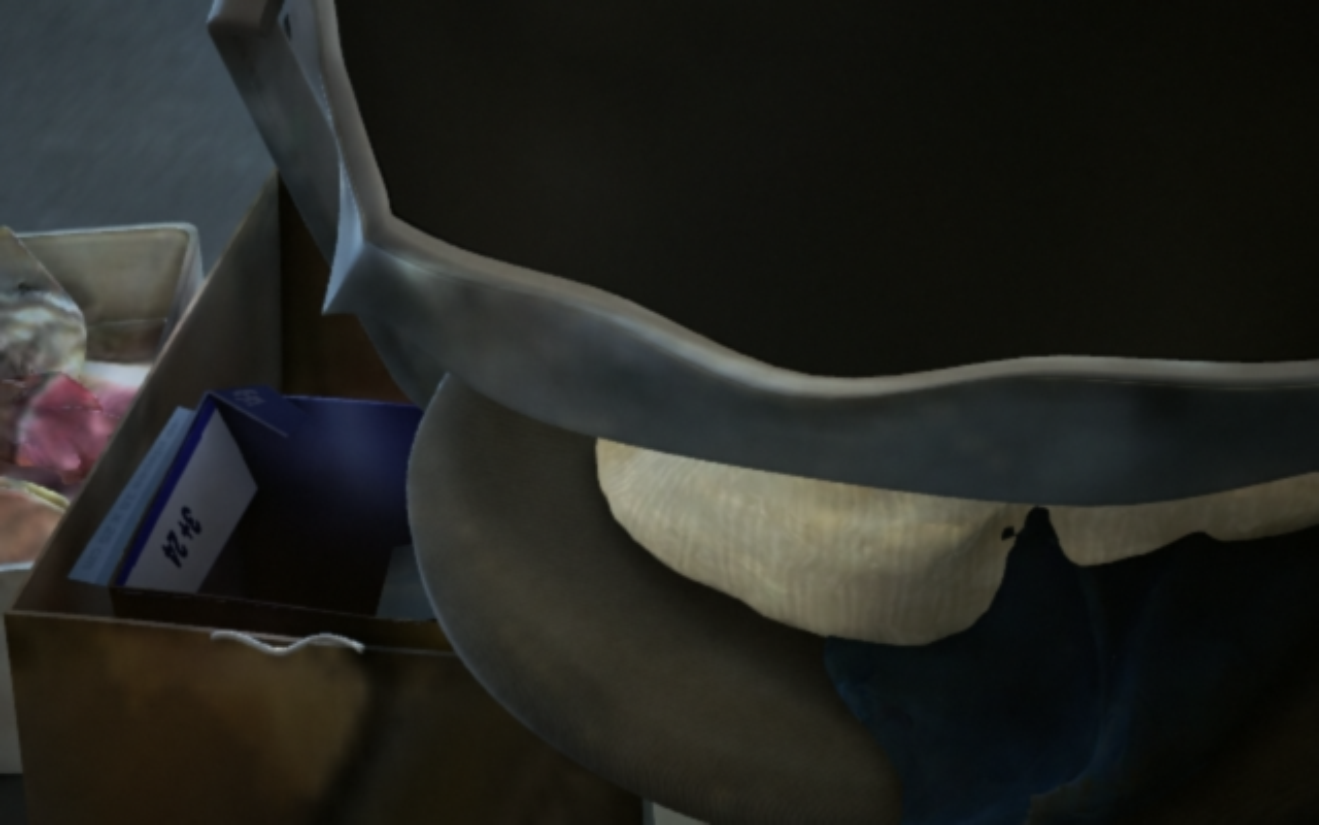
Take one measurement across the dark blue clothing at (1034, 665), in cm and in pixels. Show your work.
True size: about 17.3 cm
Edges: (824, 665), (1289, 665)
Apparent size = 1289 - 824 = 465 px
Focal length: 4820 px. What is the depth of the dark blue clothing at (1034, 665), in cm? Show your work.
Depth = focal length * true size / apparent size = 4820 * 17.3 / 465 = 179.3 cm
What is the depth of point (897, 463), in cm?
162.4
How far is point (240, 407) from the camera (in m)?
2.783
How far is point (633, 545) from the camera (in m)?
1.840
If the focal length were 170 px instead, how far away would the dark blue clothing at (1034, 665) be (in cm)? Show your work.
Depth = focal length * true size / apparent size = 170 * 17.3 / 465 = 6.3 cm
